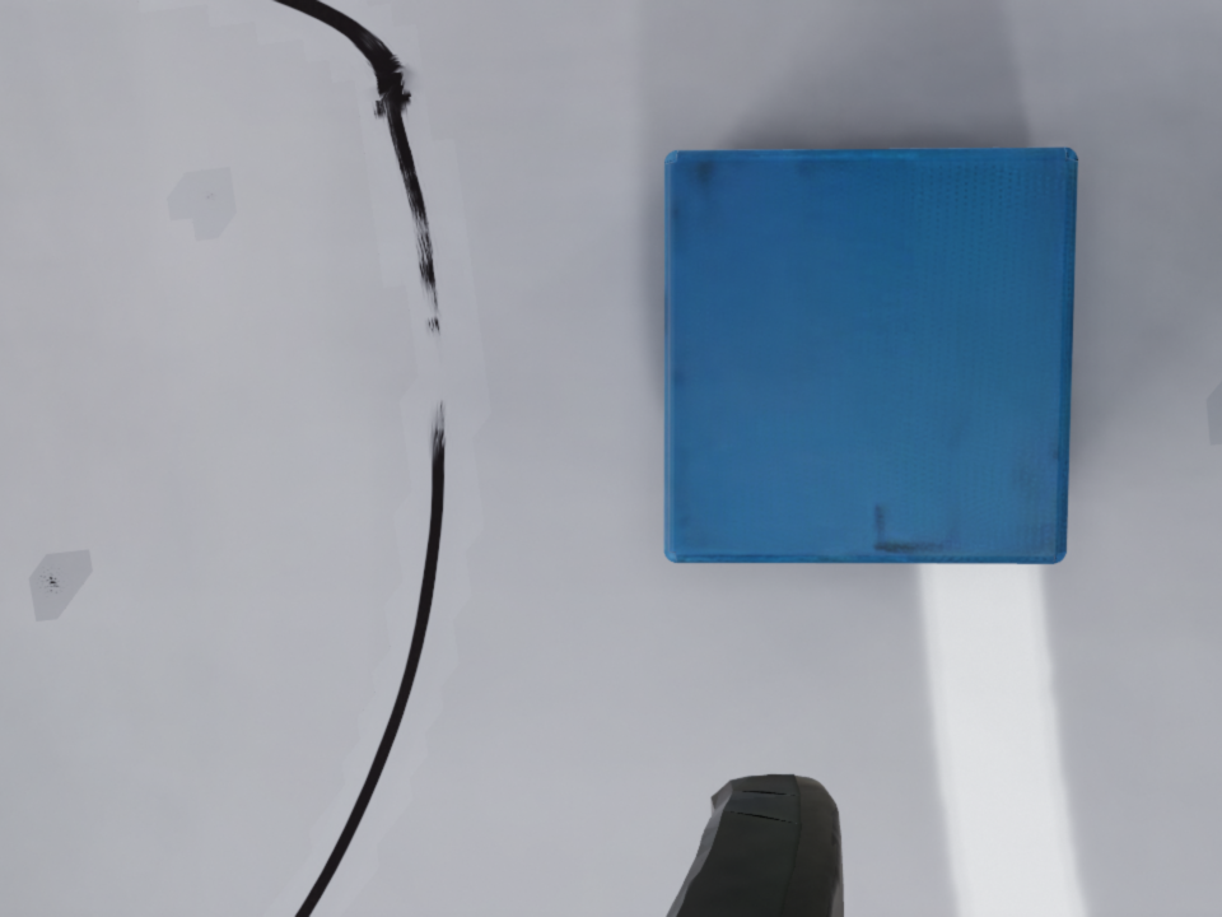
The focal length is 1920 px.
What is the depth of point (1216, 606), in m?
0.282
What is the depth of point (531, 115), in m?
0.278
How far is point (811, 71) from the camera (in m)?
0.275
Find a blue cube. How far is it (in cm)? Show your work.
Position in the image: (868, 308)
Opposite edges: (869, 562), (871, 149)
Size in the image = √((871 - 869)² + (562 - 149)²) = 413 px
Real size ≈ 5.0 cm
Distance = focal length · real size / size in the image = 1920 · 5.0 / 413 = 23.2 cm
